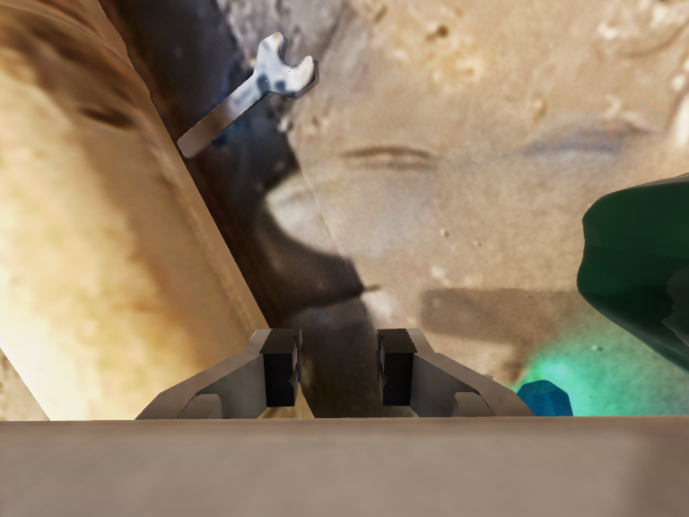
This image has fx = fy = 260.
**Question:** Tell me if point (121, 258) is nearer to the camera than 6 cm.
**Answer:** Nope.

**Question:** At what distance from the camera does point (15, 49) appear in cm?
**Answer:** 9.6

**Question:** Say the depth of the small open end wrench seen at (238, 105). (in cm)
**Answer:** 17.4

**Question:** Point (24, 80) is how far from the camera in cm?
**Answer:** 9.6

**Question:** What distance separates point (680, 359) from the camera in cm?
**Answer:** 15.2

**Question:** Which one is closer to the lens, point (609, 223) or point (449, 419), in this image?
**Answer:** point (449, 419)

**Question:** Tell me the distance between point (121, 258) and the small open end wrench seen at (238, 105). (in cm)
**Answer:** 12.6

